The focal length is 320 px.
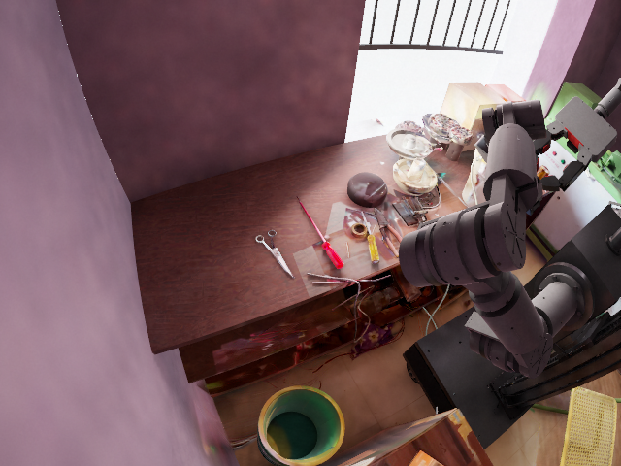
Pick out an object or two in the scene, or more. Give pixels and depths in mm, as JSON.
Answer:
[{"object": "motor", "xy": [459, 142], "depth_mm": 1179}, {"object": "yellow woven chair seat", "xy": [595, 447], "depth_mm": 721}]

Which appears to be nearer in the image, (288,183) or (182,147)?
(182,147)

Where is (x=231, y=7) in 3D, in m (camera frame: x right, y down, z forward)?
(-0.214, -0.611, 0.696)

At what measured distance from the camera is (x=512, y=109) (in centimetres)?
41.1

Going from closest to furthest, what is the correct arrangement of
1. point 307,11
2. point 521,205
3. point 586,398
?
point 521,205
point 307,11
point 586,398

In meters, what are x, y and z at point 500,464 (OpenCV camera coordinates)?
(0.949, 1.157, 1.097)

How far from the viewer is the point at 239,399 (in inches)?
51.54

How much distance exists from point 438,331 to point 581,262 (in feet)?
2.328

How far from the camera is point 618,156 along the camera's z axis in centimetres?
119.4

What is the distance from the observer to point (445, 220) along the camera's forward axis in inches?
13.21

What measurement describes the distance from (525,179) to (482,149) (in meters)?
0.358

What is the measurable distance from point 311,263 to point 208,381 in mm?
843

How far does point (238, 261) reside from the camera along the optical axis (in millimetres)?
915

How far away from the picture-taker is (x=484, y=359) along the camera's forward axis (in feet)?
3.499

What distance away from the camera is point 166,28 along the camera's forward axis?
66.3cm

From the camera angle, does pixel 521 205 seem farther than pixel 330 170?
No

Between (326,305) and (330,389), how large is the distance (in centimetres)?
47.9

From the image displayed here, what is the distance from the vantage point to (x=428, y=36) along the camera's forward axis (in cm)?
128.8
